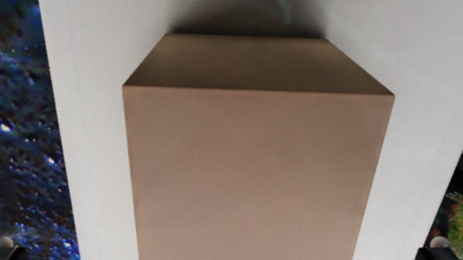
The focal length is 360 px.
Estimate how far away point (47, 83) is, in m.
0.34
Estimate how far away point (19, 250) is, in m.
0.07
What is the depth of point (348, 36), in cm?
13.0
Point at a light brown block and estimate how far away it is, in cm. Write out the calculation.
Location: (218, 179)
Edge pixels: (128, 157), (377, 164)
Apparent size = sqrt((377 - 128)^2 + (164 - 157)^2) = 249 px
Actual size ≈ 5.8 cm
Depth = focal length * actual size / apparent size = 360 * 5.8 / 249 = 8.4 cm
